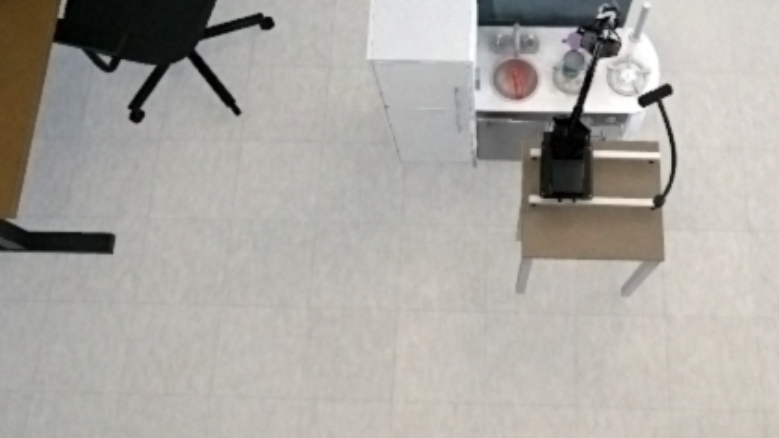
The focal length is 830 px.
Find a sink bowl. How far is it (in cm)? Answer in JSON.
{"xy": [501, 80], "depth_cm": 265.2}
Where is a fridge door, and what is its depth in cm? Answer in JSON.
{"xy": [412, 140], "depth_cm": 279.3}
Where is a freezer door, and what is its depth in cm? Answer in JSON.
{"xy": [427, 91], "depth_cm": 241.4}
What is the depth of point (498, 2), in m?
2.623
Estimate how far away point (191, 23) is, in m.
2.711
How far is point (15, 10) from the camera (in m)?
2.452
